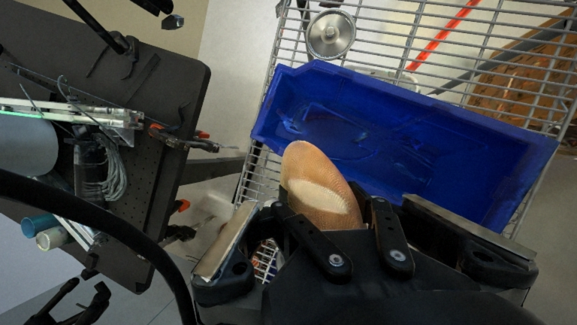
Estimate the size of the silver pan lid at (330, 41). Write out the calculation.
Physical size ≈ 10.0 cm
Edges: (330, 8), (330, 60)
Apparent size = 60 − 8 = 52 px
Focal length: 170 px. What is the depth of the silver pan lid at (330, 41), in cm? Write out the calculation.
Distance from the camera = focal length × physical size / apparent size = 170 × 10.0 / 52 = 32.7 cm
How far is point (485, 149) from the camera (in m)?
0.238
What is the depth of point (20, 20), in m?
0.456
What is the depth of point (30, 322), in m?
0.389
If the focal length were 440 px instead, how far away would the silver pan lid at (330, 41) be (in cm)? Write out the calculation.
Distance from the camera = focal length × physical size / apparent size = 440 × 10.0 / 52 = 84.6 cm
